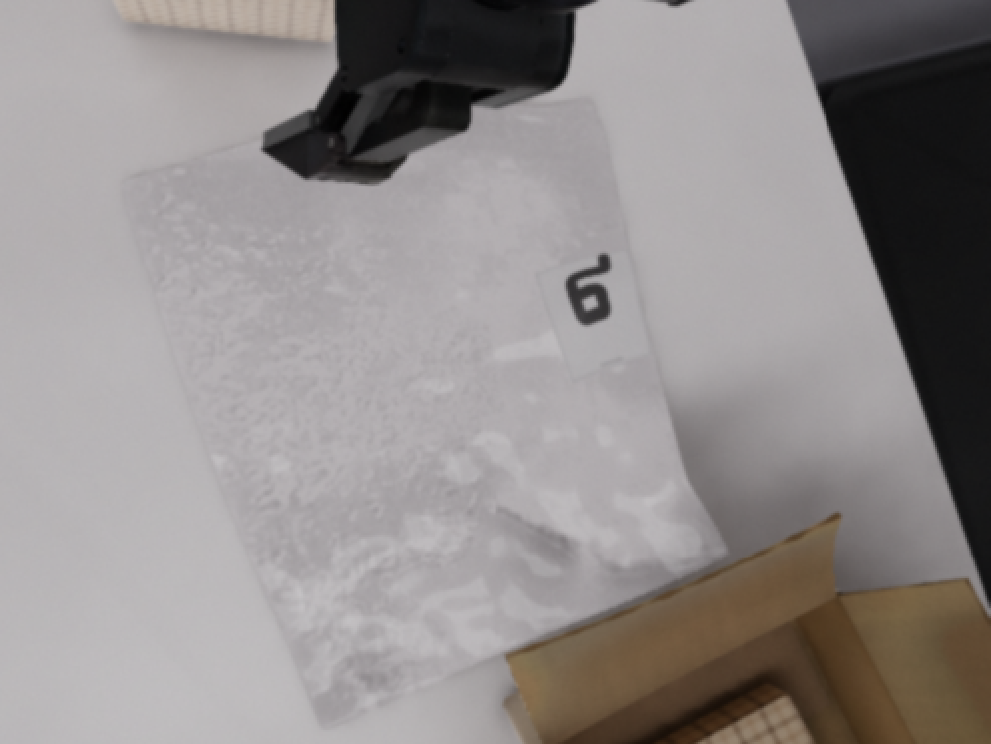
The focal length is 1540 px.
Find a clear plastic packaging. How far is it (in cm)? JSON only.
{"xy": [411, 511], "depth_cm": 69.9}
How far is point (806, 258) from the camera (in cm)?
72.6
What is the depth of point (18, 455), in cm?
70.1
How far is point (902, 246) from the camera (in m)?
1.297
